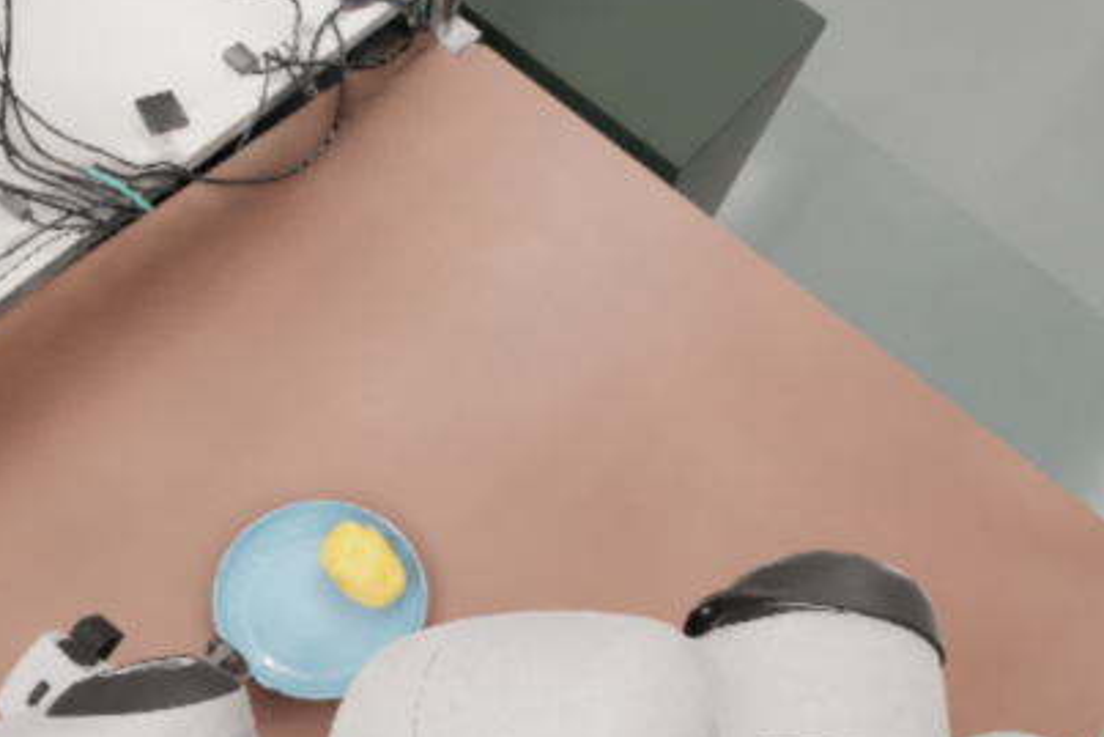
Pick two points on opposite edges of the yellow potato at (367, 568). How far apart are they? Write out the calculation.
True size ≈ 9.2 cm
Endpoints: (330, 531), (397, 598)
Apparent size = √((397 - 330)² + (598 - 531)²) = 95 px
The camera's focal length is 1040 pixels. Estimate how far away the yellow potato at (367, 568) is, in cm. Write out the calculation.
Depth = focal length · true size / apparent size = 1040 · 9.2 / 95 = 100.7 cm
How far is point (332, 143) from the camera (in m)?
1.249
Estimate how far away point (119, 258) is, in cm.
111.4
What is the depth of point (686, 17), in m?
1.591
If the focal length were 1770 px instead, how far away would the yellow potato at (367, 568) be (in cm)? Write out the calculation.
Depth = focal length · true size / apparent size = 1770 · 9.2 / 95 = 171.4 cm
